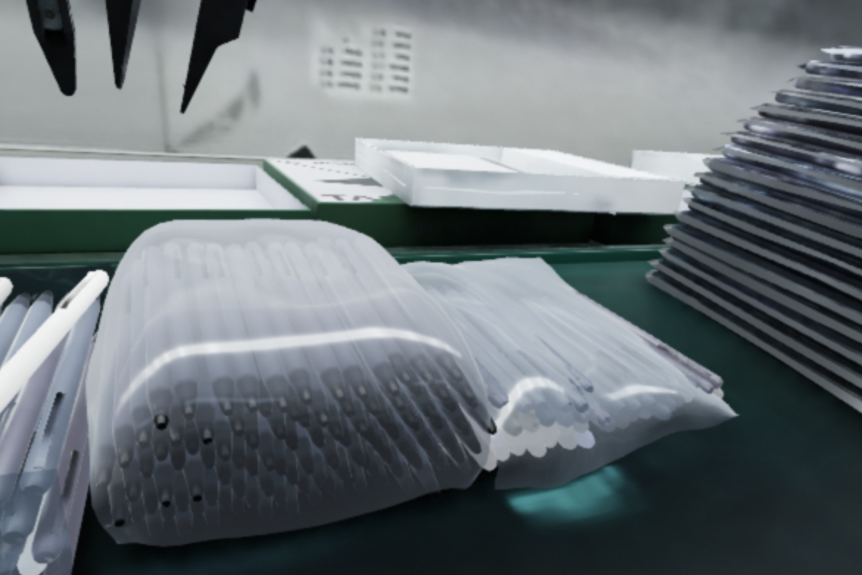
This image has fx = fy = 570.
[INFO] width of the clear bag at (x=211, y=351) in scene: 5.0 in
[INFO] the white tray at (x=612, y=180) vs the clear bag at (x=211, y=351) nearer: the clear bag
